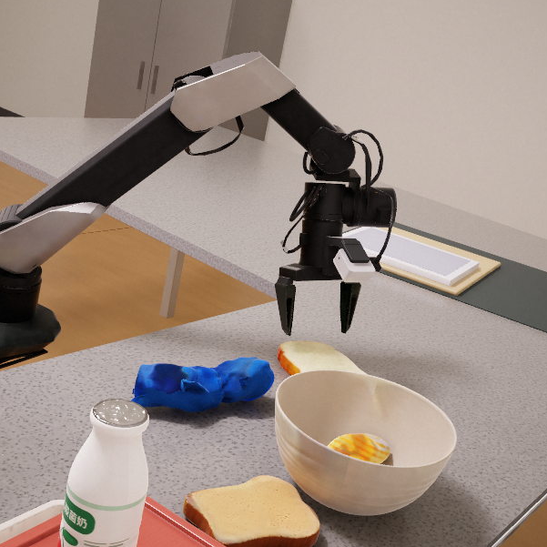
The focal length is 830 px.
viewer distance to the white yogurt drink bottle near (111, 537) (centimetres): 52.8
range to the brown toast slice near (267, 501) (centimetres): 80.6
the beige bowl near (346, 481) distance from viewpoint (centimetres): 78.7
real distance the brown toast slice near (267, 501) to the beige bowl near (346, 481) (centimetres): 8.1
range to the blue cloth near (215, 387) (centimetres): 98.0
